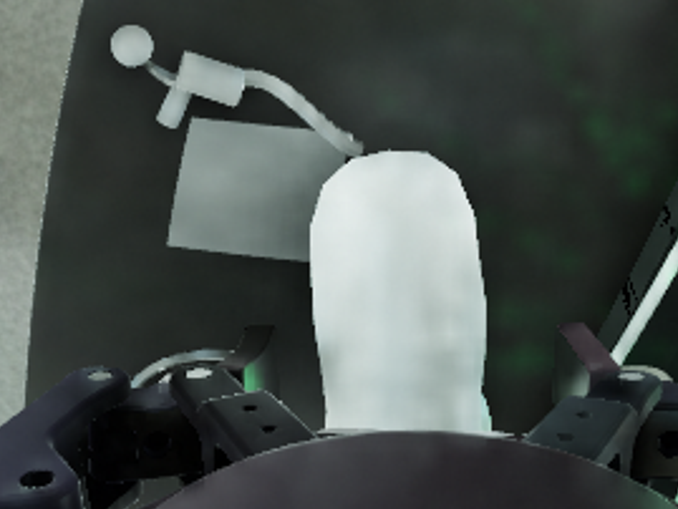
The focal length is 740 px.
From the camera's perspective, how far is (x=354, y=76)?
0.18m

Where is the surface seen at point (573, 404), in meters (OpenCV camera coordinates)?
(0.038, 0.025, 0.116)

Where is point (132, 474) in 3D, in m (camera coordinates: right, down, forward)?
(-0.042, 0.044, 0.140)

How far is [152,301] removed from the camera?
0.20 meters

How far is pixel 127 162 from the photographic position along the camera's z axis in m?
0.18

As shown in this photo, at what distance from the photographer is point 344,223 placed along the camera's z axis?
16.1 centimetres

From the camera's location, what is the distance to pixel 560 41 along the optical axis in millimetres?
177

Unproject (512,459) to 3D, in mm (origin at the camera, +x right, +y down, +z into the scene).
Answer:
(13, 16, 56)

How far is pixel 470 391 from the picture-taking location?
181 mm

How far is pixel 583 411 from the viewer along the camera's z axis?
0.372 ft

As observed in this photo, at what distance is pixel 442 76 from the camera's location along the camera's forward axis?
0.584ft

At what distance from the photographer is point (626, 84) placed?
18.4 cm
